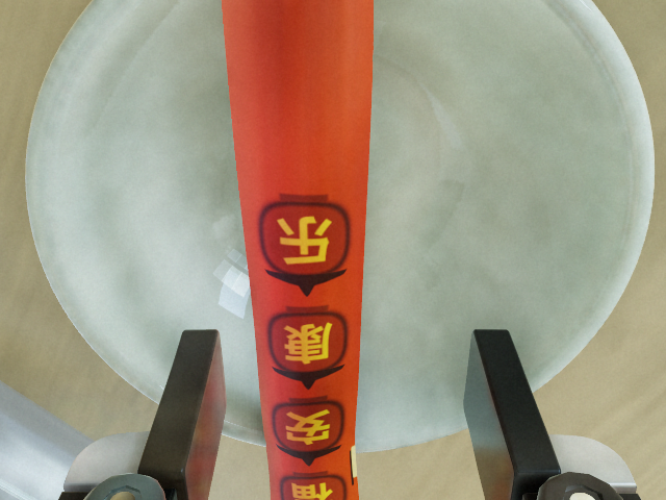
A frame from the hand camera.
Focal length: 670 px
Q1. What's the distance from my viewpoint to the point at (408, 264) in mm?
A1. 197

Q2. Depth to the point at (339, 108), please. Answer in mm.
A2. 123

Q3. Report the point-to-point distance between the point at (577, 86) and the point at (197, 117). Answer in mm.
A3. 92

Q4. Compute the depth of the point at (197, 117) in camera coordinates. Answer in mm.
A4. 174

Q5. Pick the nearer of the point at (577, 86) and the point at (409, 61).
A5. point at (577, 86)

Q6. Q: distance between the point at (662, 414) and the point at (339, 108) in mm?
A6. 203

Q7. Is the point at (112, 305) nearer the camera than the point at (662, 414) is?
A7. Yes.

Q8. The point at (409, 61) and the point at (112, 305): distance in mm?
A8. 96

